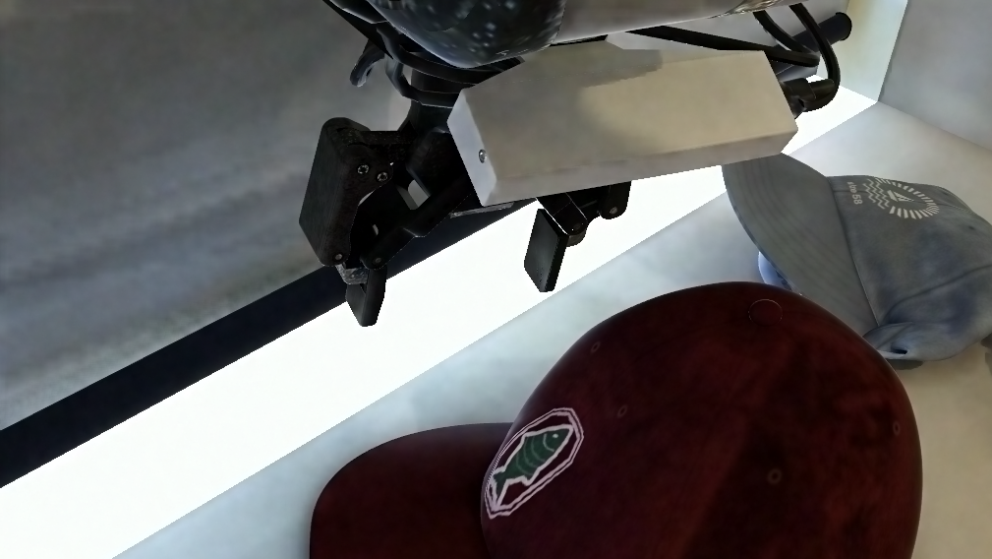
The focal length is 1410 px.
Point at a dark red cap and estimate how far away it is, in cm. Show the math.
Pixel: (749, 520)
Edge pixels: (309, 532), (922, 467)
Size in pixels = sqrt((922 - 309)**2 + (532 - 467)**2) = 616 px
Real size ~ 27.6 cm
Depth = focal length * real size / size in pixels = 1410 * 27.6 / 616 = 63.2 cm
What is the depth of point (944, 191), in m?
0.899
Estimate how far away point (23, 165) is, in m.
0.527
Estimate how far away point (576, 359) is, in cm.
63.4
